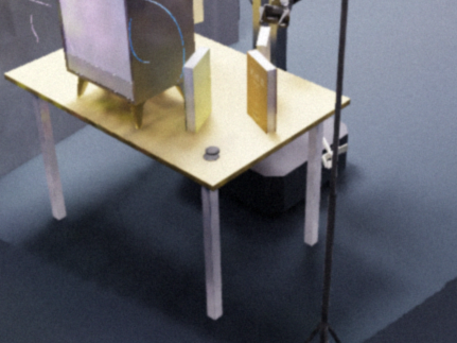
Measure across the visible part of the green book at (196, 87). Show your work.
Real span ≈ 29.3 cm
Edge pixels: (196, 51), (198, 129)
Span in pixels = sqrt((198 - 196)^2 + (129 - 51)^2) = 78 px
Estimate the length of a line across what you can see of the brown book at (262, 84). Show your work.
Real span ≈ 28.4 cm
Edge pixels: (262, 55), (262, 130)
Span in pixels = 130 - 55 = 75 px
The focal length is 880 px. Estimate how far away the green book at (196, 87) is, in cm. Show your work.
Distance from the camera = focal length * real span / span in pixels = 880 * 29.3 / 78 = 330.6 cm
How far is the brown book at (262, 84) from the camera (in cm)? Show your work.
Distance from the camera = focal length * real span / span in pixels = 880 * 28.4 / 75 = 333.2 cm
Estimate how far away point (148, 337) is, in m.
3.524
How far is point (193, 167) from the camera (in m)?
3.158
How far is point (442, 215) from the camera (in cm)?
418.8
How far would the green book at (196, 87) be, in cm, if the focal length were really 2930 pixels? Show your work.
Distance from the camera = focal length * real span / span in pixels = 2930 * 29.3 / 78 = 1100.6 cm
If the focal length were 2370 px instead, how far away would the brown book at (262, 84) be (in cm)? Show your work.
Distance from the camera = focal length * real span / span in pixels = 2370 * 28.4 / 75 = 897.4 cm
